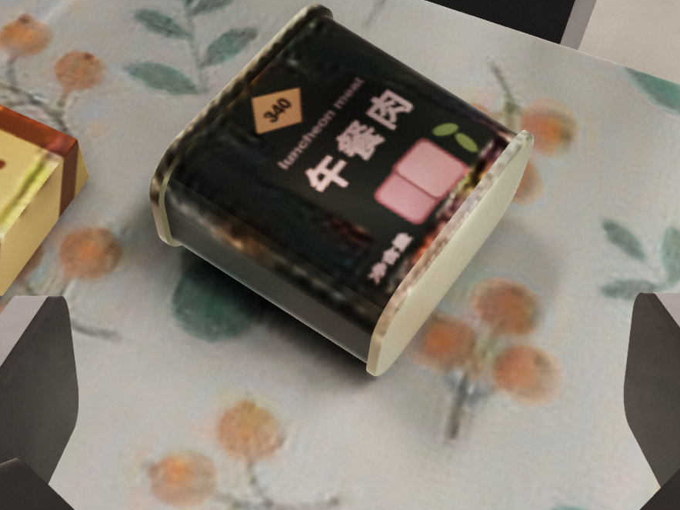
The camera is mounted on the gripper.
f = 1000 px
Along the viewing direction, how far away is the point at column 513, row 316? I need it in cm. 35.4 centimetres.
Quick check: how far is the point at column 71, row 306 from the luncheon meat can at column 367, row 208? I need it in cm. 11.4 centimetres.
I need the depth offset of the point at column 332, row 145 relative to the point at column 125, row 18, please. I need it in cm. -9.3 centimetres.
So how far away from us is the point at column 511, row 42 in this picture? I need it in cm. 41.5 centimetres.
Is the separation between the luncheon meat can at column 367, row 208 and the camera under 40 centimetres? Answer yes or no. Yes.
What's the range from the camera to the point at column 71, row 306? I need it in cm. 34.9 centimetres.
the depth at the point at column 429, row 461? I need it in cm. 32.7 centimetres.
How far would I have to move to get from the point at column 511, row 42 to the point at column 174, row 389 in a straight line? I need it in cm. 19.9 centimetres.
